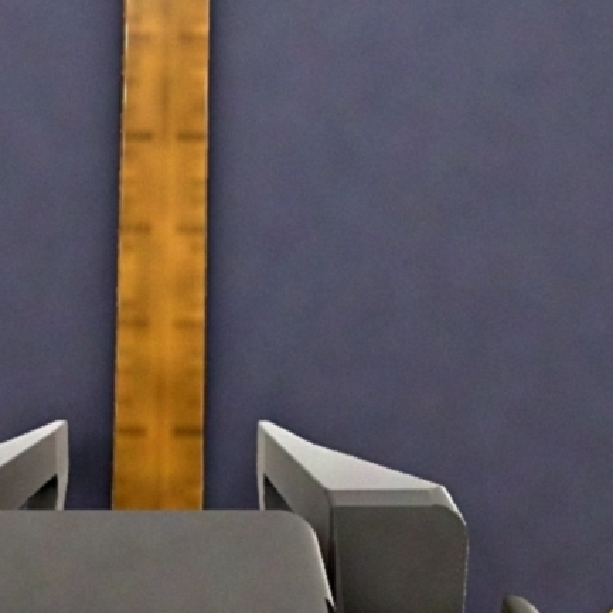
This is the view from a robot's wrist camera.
* **the long wooden ruler @ column 163, row 381 depth from viewpoint:** 19.5 centimetres
* **the surface at column 162, row 241 distance to camera:** 19.1 centimetres
* **camera depth of the surface at column 414, row 452:** 21.2 centimetres
* **the surface at column 259, row 251 distance from viewpoint:** 20.0 centimetres
* **nearest to cam (the surface at column 537, row 506|the surface at column 34, row 558):** The surface at column 34, row 558
* **true distance the surface at column 259, row 251 to the long wooden ruler @ column 163, row 381:** 4.2 centimetres
* **the surface at column 486, row 517 depth from viewpoint:** 21.7 centimetres
* **the surface at column 537, row 506–the surface at column 414, row 452 distance:** 3.4 centimetres
